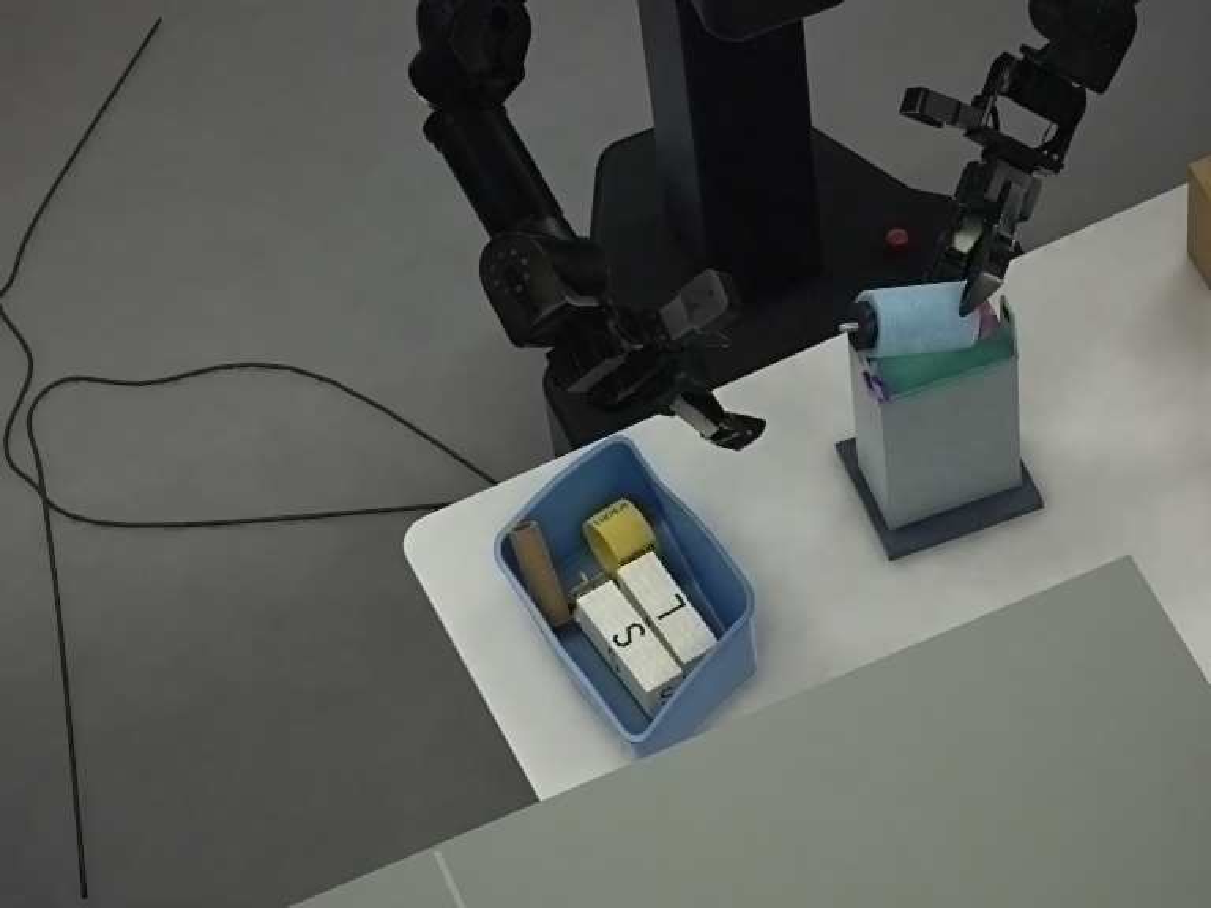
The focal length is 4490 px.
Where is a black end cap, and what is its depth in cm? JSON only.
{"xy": [858, 314], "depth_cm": 449.1}
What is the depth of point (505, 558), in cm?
470.2
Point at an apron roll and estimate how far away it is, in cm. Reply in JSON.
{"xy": [898, 316], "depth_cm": 447.9}
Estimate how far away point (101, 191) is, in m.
6.14
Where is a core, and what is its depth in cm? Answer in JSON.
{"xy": [546, 590], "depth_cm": 469.6}
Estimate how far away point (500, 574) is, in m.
4.78
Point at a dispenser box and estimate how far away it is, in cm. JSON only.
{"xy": [932, 459], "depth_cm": 467.6}
